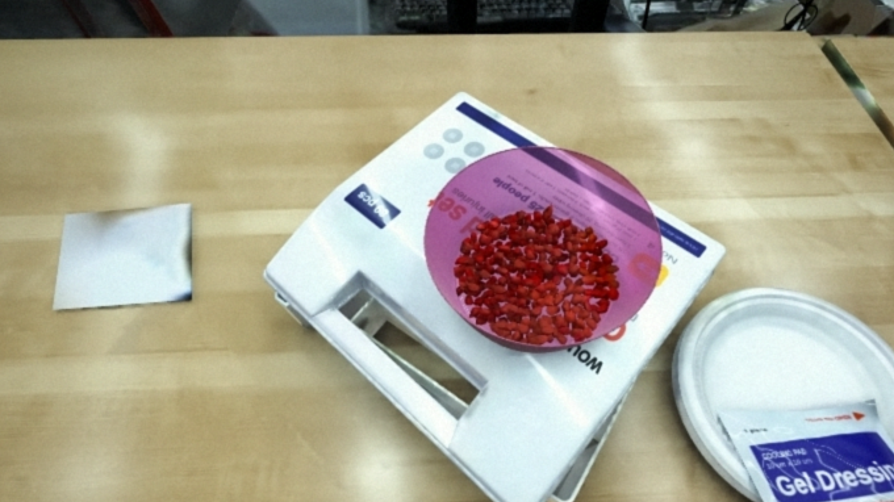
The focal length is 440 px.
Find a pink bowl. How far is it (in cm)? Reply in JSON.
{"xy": [509, 171], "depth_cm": 25.9}
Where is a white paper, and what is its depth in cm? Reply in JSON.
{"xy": [100, 262], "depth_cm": 35.2}
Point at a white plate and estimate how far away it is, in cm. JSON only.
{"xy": [844, 363], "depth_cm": 30.6}
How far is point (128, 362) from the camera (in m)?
0.314
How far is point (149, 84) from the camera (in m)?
0.465
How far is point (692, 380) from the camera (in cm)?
28.4
